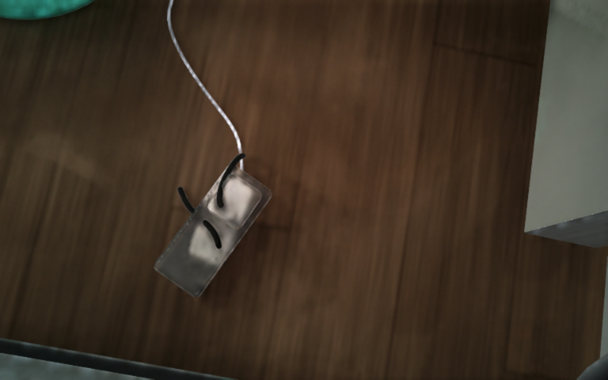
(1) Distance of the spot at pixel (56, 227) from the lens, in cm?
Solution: 81.6 centimeters
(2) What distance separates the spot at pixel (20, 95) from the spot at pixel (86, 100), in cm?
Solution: 8.5 centimeters
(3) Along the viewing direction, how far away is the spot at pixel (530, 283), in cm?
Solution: 88.0 centimeters
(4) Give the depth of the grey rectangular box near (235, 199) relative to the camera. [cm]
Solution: 79.1 centimeters
